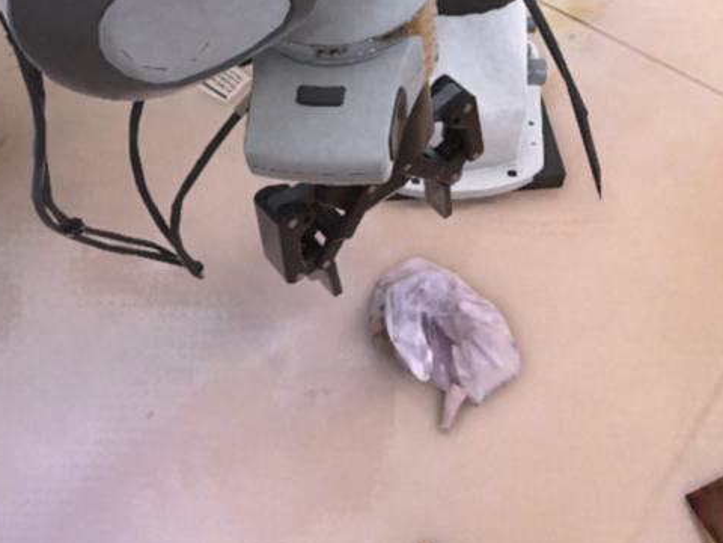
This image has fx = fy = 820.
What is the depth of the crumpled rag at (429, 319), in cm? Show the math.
Actual span ≈ 11.6 cm
Edge pixels: (390, 270), (490, 394)
Apparent span = √((490 - 390)² + (394 - 270)²) = 159 px
Distance from the camera = focal length × actual span / apparent span = 820 × 11.6 / 159 = 59.8 cm
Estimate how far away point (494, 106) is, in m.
0.63
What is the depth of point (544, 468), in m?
0.54
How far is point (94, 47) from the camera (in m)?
0.28
